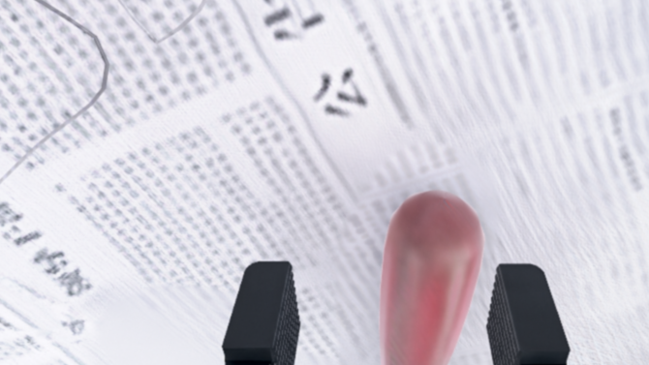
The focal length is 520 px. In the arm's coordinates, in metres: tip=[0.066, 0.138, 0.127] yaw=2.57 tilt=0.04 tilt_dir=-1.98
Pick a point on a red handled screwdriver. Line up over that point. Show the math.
Red handled screwdriver: at (419, 319)
Going straight down, the gripper lands at: (392, 172)
Offset right in the image ≈ 0.007 m
Offset up in the image ≈ -0.025 m
Image right, in the arm's axes = (cos(yaw), sin(yaw)) = (cos(2.57), sin(2.57)) = (-0.841, 0.541)
Image up, in the arm's axes = (-sin(yaw), cos(yaw)) = (-0.541, -0.841)
Move = offset right * image right + offset up * image up = 0.007 * (-0.841, 0.541) + (-0.025) * (-0.541, -0.841) = (0.008, 0.025) m
Goal = tip + move = (0.066, 0.138) + (0.008, 0.025) = (0.074, 0.163) m
Distance to move = sqrt(0.008^2 + 0.025^2) = 0.026 m
Already lined up (within 0.02 m)? 0.026 >= 0.02, so no
